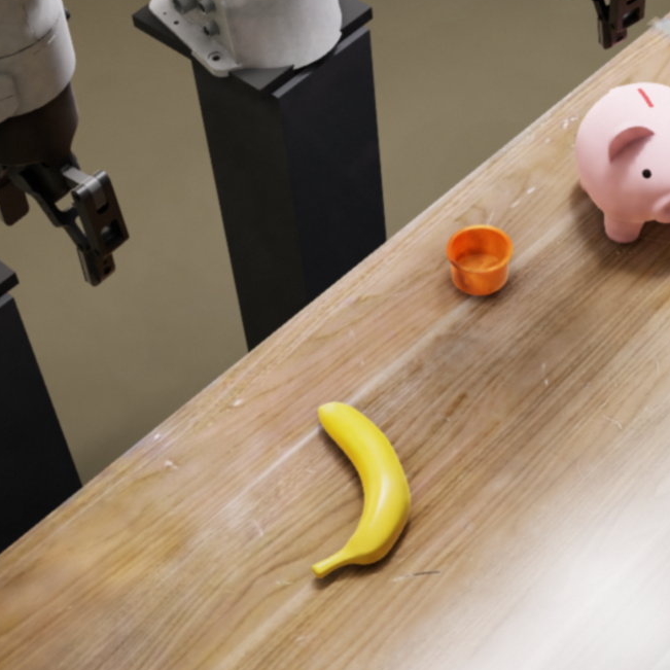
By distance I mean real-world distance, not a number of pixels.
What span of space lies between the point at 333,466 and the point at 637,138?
1.297 feet

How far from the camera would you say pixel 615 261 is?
4.733 ft

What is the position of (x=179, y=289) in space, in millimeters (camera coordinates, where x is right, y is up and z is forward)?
(-266, 78, 2659)

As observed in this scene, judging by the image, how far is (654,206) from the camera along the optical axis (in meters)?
1.390

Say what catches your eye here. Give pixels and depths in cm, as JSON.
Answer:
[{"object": "yellow banana", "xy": [340, 424], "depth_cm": 130.7}, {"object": "orange cup", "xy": [474, 257], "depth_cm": 145.5}]

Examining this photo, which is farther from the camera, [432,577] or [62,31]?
[432,577]

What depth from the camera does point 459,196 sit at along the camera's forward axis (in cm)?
151.5

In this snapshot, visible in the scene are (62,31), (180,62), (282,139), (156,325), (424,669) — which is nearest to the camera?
(62,31)

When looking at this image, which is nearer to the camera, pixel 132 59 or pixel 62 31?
pixel 62 31

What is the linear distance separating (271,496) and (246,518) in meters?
0.029

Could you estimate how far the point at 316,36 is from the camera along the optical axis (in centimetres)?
164.0

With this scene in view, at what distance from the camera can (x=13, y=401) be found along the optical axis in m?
1.559

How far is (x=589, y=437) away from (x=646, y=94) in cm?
32.5

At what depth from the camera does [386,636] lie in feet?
3.962

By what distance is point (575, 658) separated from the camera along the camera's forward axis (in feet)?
3.881

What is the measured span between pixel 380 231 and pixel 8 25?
1.043 metres

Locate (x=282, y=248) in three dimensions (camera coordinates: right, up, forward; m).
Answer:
(-0.062, 0.102, 1.838)

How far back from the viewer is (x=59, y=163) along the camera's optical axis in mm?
1003
